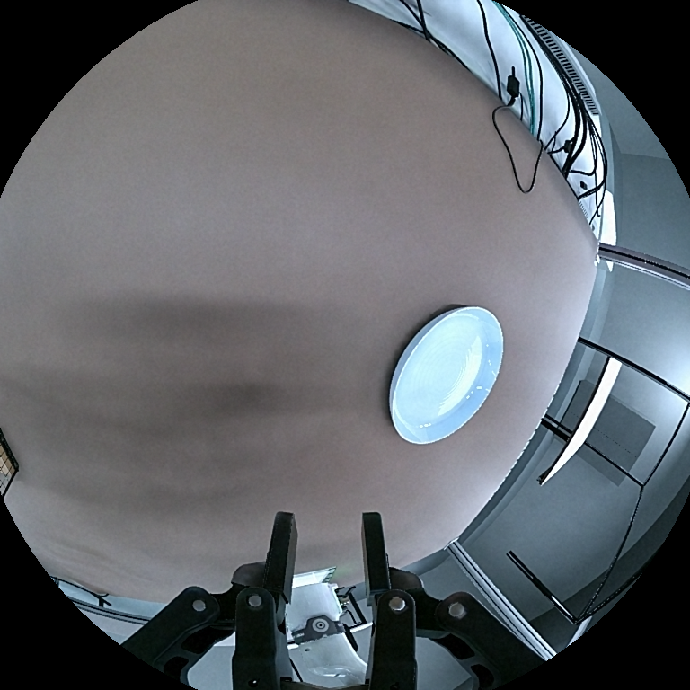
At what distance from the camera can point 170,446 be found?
20.5cm

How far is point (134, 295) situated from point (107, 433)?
0.151 metres

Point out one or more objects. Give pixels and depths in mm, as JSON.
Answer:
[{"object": "light blue plate", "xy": [469, 339], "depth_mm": 299}]

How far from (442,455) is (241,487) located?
0.321m

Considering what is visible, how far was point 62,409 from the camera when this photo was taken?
0.141 meters

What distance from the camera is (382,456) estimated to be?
12.87 inches

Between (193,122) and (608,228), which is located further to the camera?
(608,228)

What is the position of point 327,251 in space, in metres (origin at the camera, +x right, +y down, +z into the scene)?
(-0.014, -0.076, 0.200)

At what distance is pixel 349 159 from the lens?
175 mm

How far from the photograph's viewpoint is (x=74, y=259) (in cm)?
11.5

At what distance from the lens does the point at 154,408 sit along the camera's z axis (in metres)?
0.187

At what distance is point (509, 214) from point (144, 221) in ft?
1.294

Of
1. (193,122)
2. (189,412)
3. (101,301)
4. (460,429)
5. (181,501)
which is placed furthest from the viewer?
(460,429)

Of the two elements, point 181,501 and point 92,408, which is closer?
point 92,408

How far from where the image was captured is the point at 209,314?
0.597 feet

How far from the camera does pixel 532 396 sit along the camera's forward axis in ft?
1.589

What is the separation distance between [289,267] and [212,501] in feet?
0.943

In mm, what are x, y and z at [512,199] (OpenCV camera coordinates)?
(223, -193, 255)
